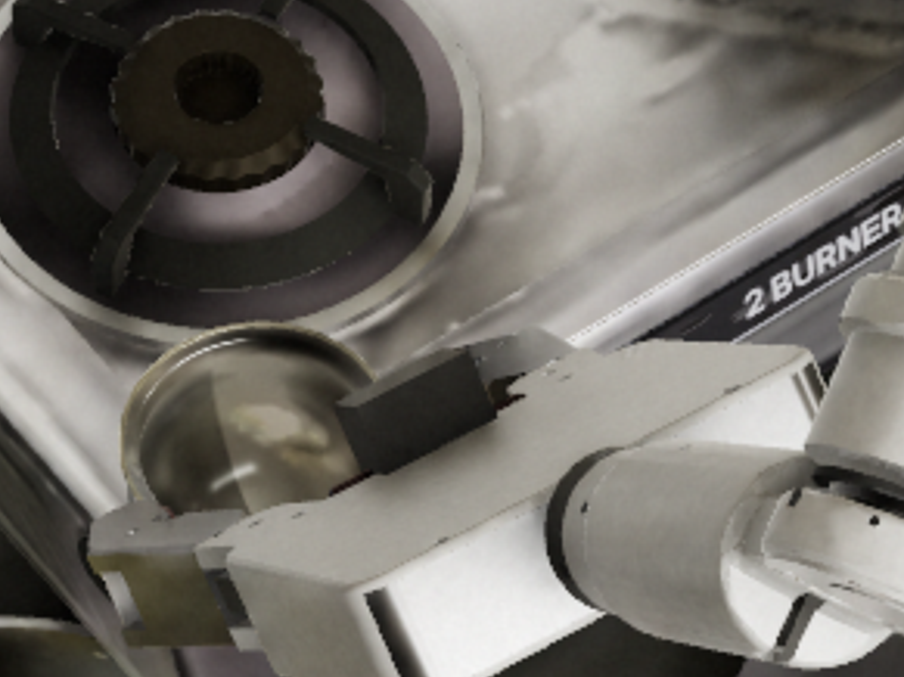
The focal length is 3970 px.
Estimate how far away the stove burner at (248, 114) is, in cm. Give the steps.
True span ≈ 16.8 cm
Opposite edges: (15, 161), (422, 80)
Apparent span = sqrt((422 - 15)^2 + (161 - 80)^2) = 415 px
Depth = focal length * true span / apparent span = 3970 * 16.8 / 415 = 160.7 cm
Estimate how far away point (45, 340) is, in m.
1.546
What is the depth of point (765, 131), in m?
1.599
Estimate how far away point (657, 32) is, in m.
1.625
